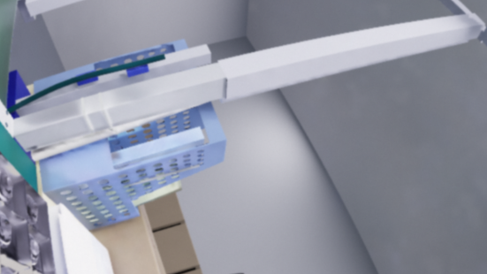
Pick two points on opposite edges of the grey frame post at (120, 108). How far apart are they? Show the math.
True size ≈ 5.7 cm
Edge pixels: (115, 88), (124, 123)
Apparent size = √((124 - 115)² + (123 - 88)²) = 36 px
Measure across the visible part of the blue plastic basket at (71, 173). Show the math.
True size ≈ 31.6 cm
Edge pixels: (52, 200), (226, 140)
Apparent size = √((226 - 52)² + (200 - 140)²) = 184 px
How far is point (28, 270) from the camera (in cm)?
31.5
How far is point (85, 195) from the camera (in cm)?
58.6
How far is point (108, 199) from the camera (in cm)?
63.0
